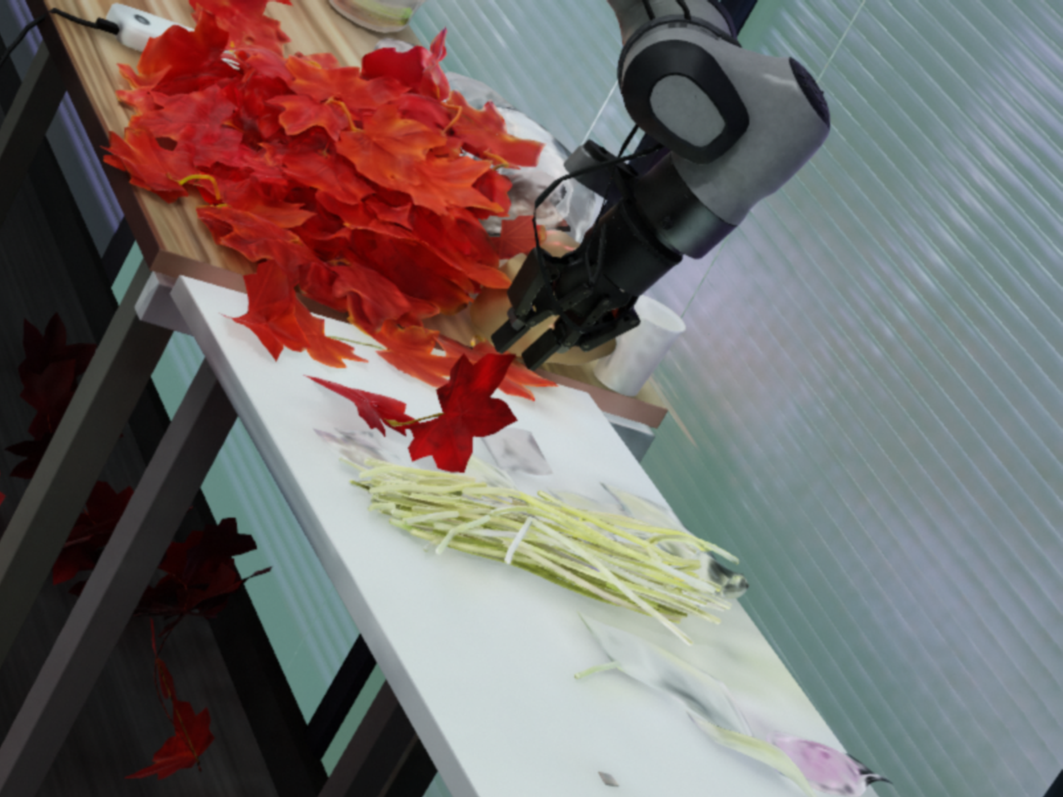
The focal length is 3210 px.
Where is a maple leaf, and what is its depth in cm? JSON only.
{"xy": [358, 283], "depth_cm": 315.4}
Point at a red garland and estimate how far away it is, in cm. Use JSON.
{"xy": [208, 571], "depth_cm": 397.5}
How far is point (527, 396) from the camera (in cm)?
314.8
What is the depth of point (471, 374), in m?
2.921
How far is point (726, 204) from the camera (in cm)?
276.4
